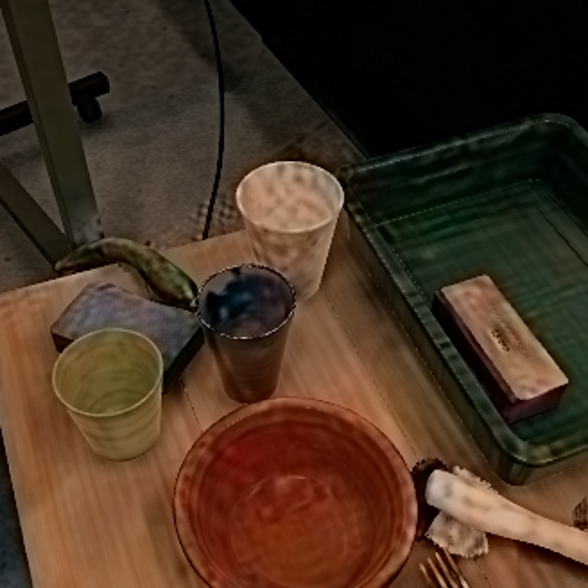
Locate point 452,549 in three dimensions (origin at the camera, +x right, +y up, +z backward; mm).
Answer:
(113, -182, -582)

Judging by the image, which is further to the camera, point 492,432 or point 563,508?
point 563,508

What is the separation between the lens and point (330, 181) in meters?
0.713

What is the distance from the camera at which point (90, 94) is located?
1.631m

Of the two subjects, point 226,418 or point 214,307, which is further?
point 214,307

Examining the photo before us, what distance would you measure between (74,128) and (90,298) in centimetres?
39.1

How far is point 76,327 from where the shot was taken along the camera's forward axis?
700mm

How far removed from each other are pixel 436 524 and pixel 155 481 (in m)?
0.216

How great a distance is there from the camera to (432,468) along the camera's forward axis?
61.4 centimetres

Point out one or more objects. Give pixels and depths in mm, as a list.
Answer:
- dark cup (246,345): 600 mm
- orange bowl (291,504): 613 mm
- green cup (94,384): 650 mm
- green long vegetable (180,287): 731 mm

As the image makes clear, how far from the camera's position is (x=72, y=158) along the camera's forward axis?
1.063m

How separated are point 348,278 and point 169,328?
18.1 centimetres

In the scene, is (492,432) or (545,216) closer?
(492,432)

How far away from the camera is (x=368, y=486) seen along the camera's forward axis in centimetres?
59.2

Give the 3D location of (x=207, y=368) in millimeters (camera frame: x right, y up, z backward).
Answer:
(-75, -64, -707)

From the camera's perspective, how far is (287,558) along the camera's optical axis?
58.5cm

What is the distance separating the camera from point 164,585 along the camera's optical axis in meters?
0.578

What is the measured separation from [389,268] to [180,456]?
9.04 inches
